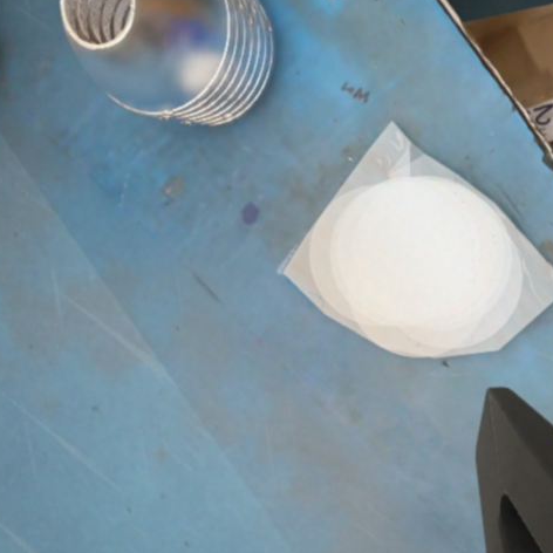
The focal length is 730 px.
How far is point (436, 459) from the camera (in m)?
0.363
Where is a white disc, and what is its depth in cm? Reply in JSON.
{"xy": [386, 264], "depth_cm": 33.9}
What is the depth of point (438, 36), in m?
0.328
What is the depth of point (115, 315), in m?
0.402
